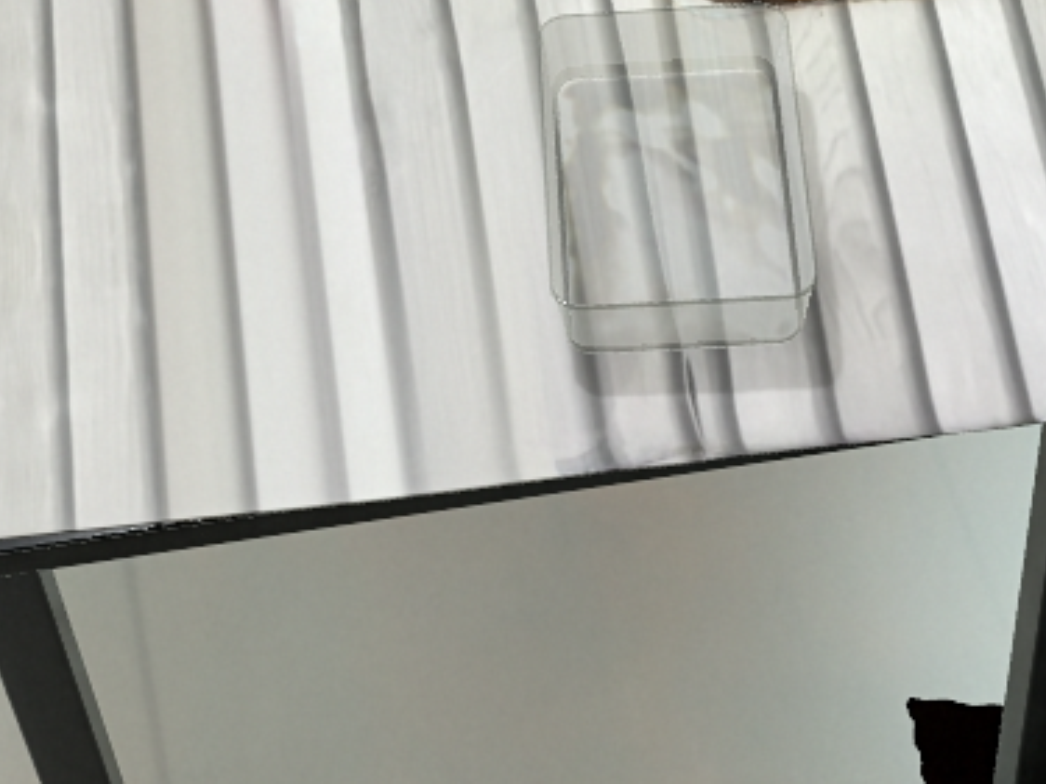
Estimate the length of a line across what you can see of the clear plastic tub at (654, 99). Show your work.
True size ≈ 12.2 cm
Opposite edges: (544, 185), (805, 171)
Size in pixels = √((805 - 544)² + (185 - 171)²) = 261 px
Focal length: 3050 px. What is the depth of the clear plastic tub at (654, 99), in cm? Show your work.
Depth = focal length × true size / size in pixels = 3050 × 12.2 / 261 = 142.6 cm
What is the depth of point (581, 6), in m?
1.553
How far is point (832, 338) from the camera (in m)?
1.406
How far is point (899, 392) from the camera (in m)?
1.383
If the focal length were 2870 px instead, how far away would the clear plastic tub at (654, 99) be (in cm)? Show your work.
Depth = focal length × true size / size in pixels = 2870 × 12.2 / 261 = 134.2 cm
